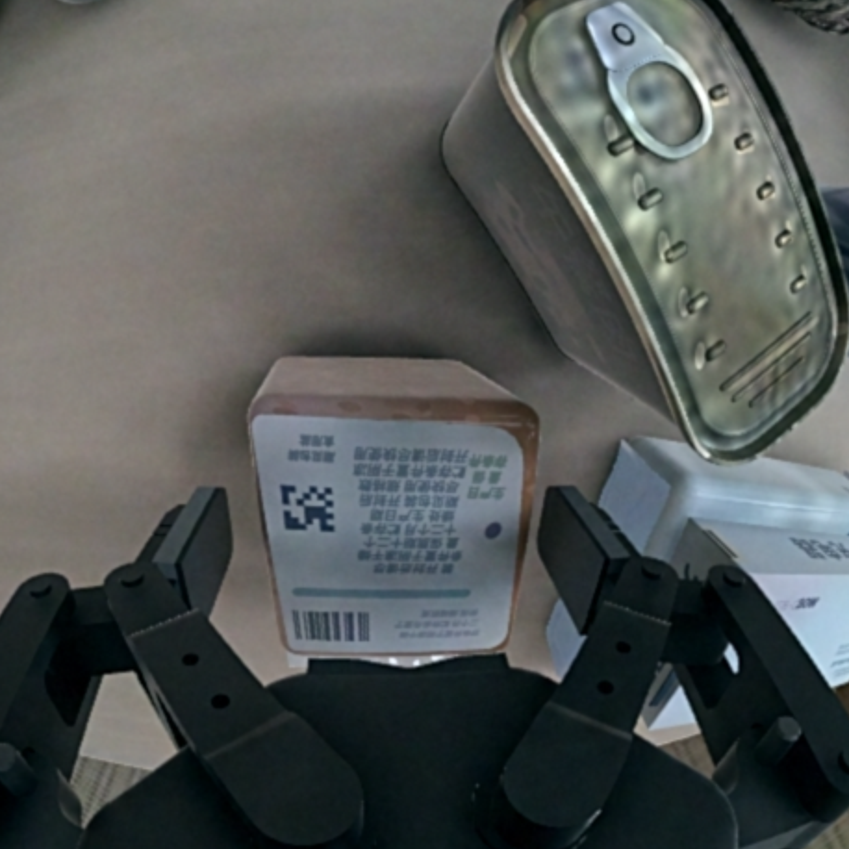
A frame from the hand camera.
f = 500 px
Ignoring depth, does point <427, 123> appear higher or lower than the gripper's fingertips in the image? Higher.
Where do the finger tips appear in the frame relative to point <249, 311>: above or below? Below.
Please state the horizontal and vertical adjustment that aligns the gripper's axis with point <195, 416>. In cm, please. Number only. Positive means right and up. [-6.4, 1.4]
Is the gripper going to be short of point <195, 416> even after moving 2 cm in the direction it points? Yes.
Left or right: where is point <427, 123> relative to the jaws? right
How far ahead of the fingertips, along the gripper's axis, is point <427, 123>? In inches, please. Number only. 1.5
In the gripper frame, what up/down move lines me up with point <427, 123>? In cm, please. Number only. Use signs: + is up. 10.9
